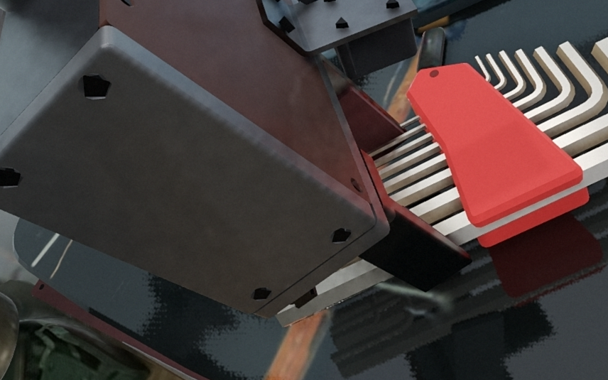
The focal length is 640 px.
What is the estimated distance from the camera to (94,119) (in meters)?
0.114

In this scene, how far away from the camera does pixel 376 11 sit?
191 mm

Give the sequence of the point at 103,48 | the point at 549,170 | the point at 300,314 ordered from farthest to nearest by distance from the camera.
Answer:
1. the point at 300,314
2. the point at 549,170
3. the point at 103,48

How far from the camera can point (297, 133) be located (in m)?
0.146

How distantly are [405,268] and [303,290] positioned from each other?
7.6 cm

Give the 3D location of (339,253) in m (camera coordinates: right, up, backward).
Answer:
(0.009, -0.016, -0.157)

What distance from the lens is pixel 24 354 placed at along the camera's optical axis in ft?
3.805

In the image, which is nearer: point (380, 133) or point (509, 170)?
point (509, 170)

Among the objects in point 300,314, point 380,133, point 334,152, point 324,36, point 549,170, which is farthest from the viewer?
point 380,133

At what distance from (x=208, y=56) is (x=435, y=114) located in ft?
0.521

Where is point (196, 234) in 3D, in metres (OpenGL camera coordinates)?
(-0.024, -0.010, -0.141)

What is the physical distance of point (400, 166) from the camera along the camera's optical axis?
0.274 metres

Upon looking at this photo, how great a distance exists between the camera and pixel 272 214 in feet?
0.465

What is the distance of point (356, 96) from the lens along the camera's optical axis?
10.40 inches

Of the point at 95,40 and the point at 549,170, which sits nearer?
the point at 95,40

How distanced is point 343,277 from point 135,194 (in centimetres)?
13.5

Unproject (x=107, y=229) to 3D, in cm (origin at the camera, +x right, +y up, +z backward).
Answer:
(-4.1, -0.8, -13.4)

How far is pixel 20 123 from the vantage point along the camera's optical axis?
0.114 meters

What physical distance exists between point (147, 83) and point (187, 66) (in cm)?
1.3

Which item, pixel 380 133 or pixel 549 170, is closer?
pixel 549 170

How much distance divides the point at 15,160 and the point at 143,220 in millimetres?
29

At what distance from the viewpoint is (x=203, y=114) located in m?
0.118
